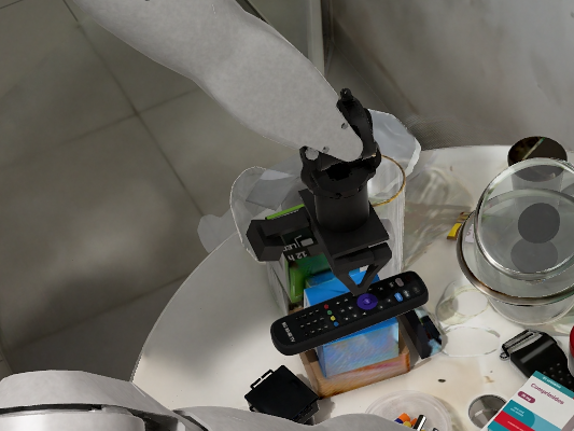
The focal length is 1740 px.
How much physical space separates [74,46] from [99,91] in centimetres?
15.3

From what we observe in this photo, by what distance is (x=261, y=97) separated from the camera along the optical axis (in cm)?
169.6

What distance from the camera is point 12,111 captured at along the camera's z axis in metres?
3.511

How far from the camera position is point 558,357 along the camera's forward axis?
205.8cm

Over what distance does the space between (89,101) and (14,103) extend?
156mm

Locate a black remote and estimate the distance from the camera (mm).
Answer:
(347, 308), 1991 mm

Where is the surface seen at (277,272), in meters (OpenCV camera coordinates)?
(-0.012, 0.068, 2.084)

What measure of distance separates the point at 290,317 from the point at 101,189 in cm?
140.7

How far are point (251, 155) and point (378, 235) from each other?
1.533 m

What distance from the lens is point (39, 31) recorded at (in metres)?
3.671

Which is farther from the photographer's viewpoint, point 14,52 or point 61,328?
point 14,52

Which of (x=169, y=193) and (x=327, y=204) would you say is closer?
(x=327, y=204)

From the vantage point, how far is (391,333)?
78.85 inches

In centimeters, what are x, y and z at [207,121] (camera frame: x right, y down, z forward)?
(-15.7, -18.6, 344.0)

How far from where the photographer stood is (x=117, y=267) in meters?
3.199

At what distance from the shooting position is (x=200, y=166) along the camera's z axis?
3356 mm

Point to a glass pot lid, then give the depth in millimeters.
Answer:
(541, 209), 2064 millimeters

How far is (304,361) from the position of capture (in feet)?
6.814

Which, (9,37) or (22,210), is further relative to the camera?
(9,37)
